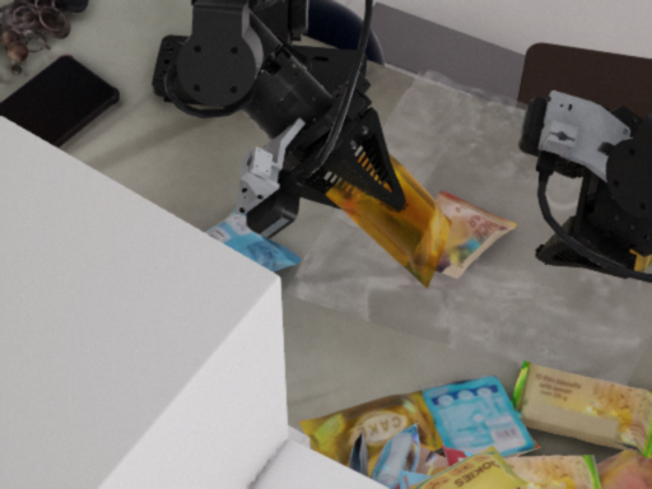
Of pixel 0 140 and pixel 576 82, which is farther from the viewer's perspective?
pixel 576 82

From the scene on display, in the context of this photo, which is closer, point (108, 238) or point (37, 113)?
point (108, 238)

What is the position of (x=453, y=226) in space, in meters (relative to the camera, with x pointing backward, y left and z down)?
(-1.479, -0.112, -0.016)

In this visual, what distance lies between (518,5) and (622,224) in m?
1.180

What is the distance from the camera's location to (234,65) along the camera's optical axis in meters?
1.192

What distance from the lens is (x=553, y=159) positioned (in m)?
1.244

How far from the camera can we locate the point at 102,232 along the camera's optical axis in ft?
3.202

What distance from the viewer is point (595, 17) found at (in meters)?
2.369

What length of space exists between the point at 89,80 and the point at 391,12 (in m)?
0.850

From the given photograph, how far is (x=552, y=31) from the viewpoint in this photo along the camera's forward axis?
2.354 meters

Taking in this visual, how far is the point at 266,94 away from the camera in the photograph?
1.268 m

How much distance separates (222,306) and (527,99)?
40.02 inches

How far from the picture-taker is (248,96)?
4.127 feet

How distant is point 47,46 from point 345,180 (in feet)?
1.568

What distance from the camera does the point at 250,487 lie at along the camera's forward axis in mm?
1093

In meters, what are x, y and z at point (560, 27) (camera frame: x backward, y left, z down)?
(-2.358, -0.329, -0.304)

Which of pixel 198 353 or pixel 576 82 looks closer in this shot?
pixel 198 353
